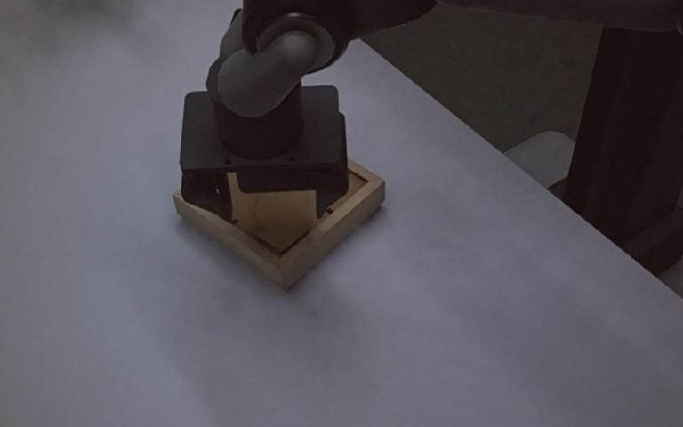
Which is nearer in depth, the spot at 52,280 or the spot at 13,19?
the spot at 52,280
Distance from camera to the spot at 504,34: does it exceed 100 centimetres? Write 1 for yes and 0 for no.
1
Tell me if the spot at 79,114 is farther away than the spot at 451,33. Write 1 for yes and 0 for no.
0
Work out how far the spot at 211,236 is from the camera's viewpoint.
66.3 centimetres
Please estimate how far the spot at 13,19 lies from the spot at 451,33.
111.9 centimetres
